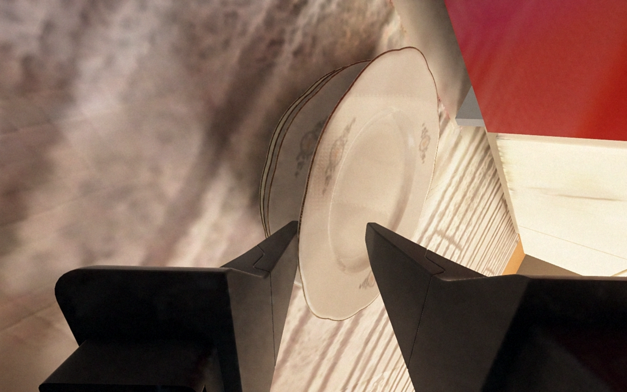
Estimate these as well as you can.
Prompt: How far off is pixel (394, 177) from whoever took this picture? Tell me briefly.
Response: Approximately 18.5 centimeters.

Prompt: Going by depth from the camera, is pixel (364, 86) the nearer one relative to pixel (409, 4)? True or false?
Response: true

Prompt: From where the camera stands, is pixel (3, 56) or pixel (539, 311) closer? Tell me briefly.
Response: Pixel (539, 311).

